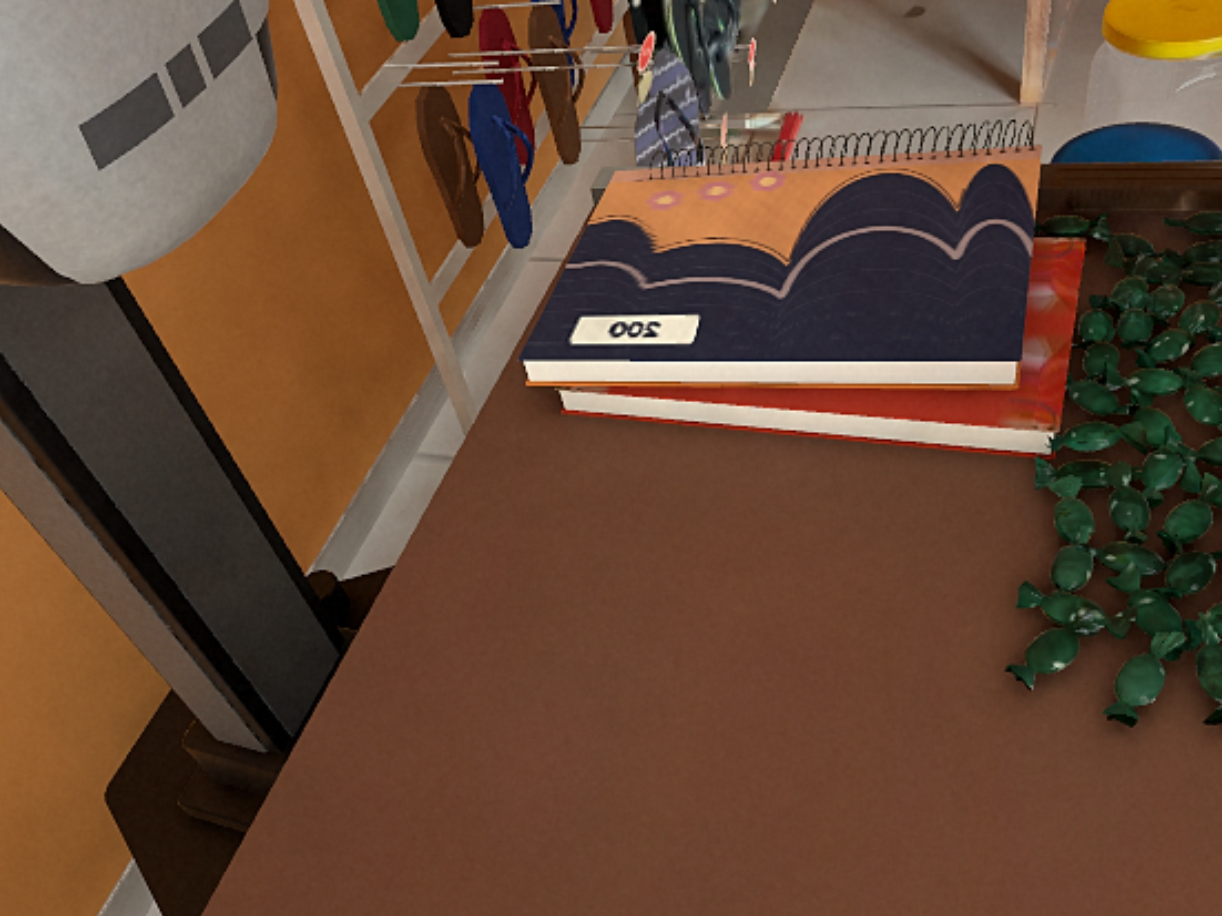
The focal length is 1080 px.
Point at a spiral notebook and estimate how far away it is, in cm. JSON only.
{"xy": [713, 276], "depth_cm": 65.3}
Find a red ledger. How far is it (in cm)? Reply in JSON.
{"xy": [919, 420], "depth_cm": 56.7}
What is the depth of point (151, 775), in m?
1.26
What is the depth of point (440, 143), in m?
1.49
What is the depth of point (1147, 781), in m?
0.43
